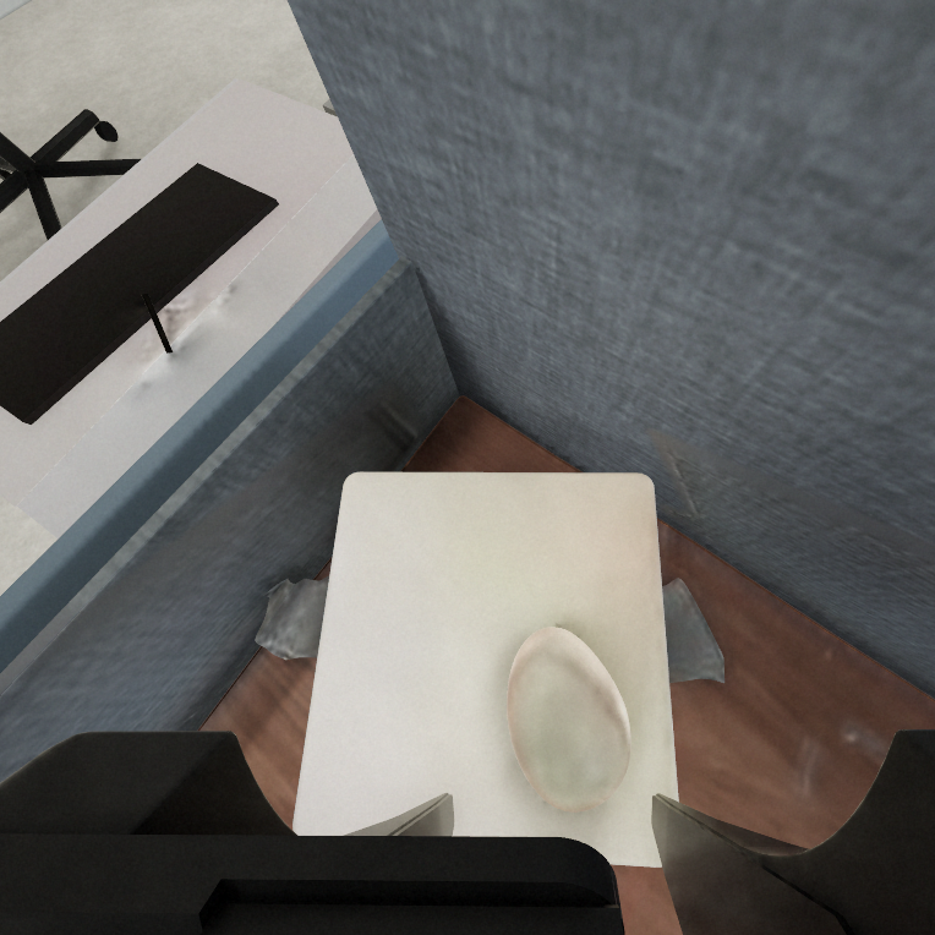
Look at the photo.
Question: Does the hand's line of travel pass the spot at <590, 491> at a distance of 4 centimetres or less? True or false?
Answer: false

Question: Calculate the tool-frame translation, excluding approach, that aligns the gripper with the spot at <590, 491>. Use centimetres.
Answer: It's 1.9 centimetres right and 8.3 centimetres up.

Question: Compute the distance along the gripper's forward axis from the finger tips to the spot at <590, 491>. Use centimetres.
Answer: 7.8 centimetres forward.

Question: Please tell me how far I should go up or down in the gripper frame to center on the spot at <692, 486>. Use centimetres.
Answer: It's 7.5 centimetres up.

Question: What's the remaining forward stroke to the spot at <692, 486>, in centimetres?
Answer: Approx. 12.4 centimetres.

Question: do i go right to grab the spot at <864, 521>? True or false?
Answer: true

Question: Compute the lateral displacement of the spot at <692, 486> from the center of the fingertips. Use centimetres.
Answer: It comes to 8.4 centimetres right.

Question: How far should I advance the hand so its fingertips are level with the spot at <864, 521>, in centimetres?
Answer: About 5.7 centimetres, forward only.

